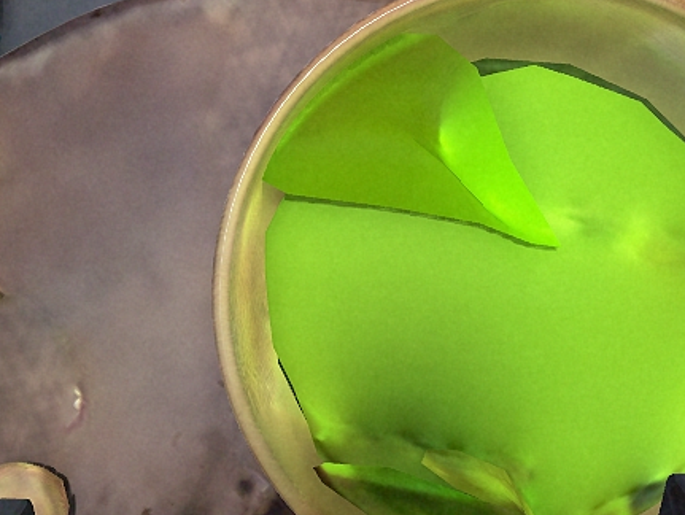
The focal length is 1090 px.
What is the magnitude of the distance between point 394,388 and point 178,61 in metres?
0.095

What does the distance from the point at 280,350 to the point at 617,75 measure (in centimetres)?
8.9

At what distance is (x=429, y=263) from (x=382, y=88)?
0.109ft

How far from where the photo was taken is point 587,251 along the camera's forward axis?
20.4 cm

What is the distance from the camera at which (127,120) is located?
249 millimetres

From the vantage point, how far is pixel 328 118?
19.7cm

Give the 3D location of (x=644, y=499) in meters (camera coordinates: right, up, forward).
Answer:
(0.058, -0.046, 0.209)

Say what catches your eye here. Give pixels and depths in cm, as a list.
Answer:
- green lettuce leaves (458, 366): 20.4 cm

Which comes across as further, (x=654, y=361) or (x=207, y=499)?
(x=207, y=499)

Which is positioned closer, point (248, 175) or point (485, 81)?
point (248, 175)

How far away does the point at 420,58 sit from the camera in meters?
0.200

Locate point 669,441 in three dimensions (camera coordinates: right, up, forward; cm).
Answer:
(6.3, -3.5, 20.8)

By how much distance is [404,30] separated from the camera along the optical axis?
200 mm

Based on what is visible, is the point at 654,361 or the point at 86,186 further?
the point at 86,186

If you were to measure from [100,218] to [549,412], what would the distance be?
0.362 feet

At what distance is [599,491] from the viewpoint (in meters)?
0.207

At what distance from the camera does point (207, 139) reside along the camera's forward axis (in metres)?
0.248

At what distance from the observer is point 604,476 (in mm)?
207
